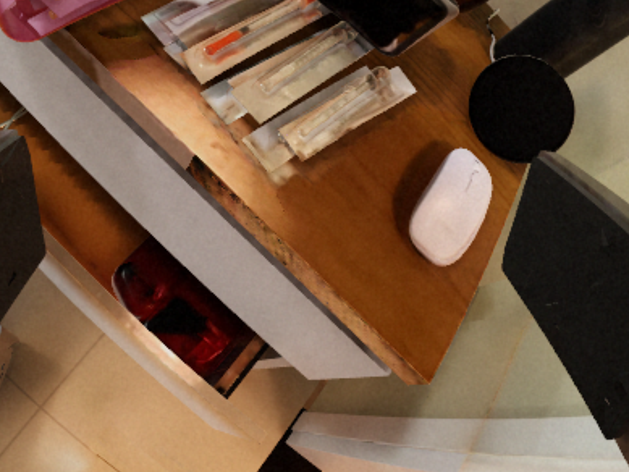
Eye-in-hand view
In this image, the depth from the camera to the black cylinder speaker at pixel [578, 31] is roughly 40.4 cm.
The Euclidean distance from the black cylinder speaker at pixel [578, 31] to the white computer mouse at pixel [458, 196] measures 24.6 cm.
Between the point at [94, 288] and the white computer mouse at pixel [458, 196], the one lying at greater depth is the point at [94, 288].
